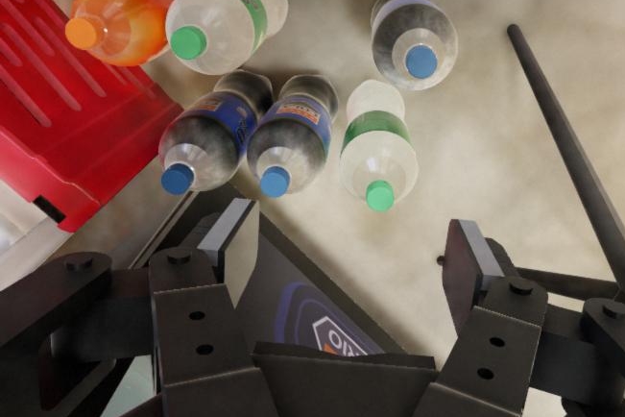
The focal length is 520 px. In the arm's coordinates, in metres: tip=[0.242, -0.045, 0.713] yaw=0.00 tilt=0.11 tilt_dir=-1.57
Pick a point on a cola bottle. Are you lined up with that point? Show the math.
Cola bottle: pixel (403, 18)
Going straight down, the gripper lands at: (370, 7)
Offset right in the image: about 0.034 m
Offset up in the image: about 0.021 m (measured parallel to the ground, though from here the point appears below the landing spot)
Image right, in the arm's axes = (cos(yaw), sin(yaw)) = (cos(0.00), sin(0.00)) = (1.000, 0.000)
Image up, in the arm's axes = (-sin(yaw), cos(yaw)) = (0.000, 1.000)
Move = offset right * image right + offset up * image up = 0.034 * (1.000, 0.000) + 0.021 * (0.000, 1.000) = (0.034, 0.021) m
Goal = tip + move = (0.242, -0.045) + (0.034, 0.021) = (0.276, -0.024) m
Distance to move = sqrt(0.034^2 + 0.021^2) = 0.040 m
Lined up (within 0.02 m)? 0.040 >= 0.02, so no
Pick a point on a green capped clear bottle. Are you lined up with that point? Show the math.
Green capped clear bottle: pixel (372, 155)
Going straight down, the gripper lands at: (370, 7)
Offset right in the image: about 0.017 m
Offset up in the image: about -0.126 m
Image right, in the arm's axes = (cos(yaw), sin(yaw)) = (cos(0.00), sin(0.00)) = (1.000, 0.000)
Image up, in the arm's axes = (-sin(yaw), cos(yaw)) = (0.000, 1.000)
Move = offset right * image right + offset up * image up = 0.017 * (1.000, 0.000) + (-0.126) * (0.000, 1.000) = (0.017, -0.126) m
Goal = tip + move = (0.242, -0.045) + (0.017, -0.126) = (0.259, -0.171) m
Distance to move = sqrt(0.017^2 + (-0.126)^2) = 0.127 m
Lined up (within 0.02 m)? 0.127 >= 0.02, so no
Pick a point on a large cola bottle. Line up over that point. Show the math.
Large cola bottle: pixel (213, 151)
Going straight down, the gripper lands at: (370, 7)
Offset right in the image: about -0.158 m
Offset up in the image: about -0.142 m
Image right, in the arm's axes = (cos(yaw), sin(yaw)) = (cos(0.00), sin(0.00)) = (1.000, 0.000)
Image up, in the arm's axes = (-sin(yaw), cos(yaw)) = (0.000, 1.000)
Move = offset right * image right + offset up * image up = -0.158 * (1.000, 0.000) + (-0.142) * (0.000, 1.000) = (-0.158, -0.142) m
Goal = tip + move = (0.242, -0.045) + (-0.158, -0.142) = (0.084, -0.187) m
Distance to move = sqrt((-0.158)^2 + (-0.142)^2) = 0.212 m
Lined up to begin with (within 0.02 m)? 0.212 >= 0.02, so no
